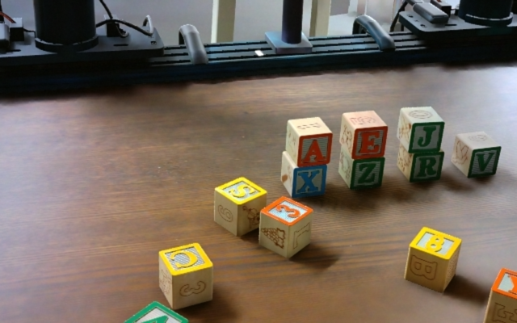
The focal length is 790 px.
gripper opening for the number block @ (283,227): 3.9cm
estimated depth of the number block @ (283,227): 58.6cm
